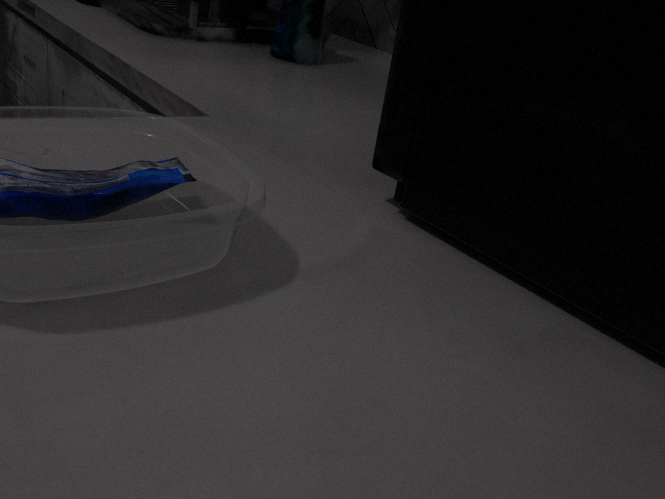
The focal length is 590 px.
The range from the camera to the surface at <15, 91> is 1179 mm.
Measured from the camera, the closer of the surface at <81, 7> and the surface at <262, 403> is the surface at <262, 403>.
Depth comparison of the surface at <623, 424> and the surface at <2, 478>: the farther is the surface at <623, 424>.
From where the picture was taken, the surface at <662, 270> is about 300 mm away.
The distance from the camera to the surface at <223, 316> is 282 mm.
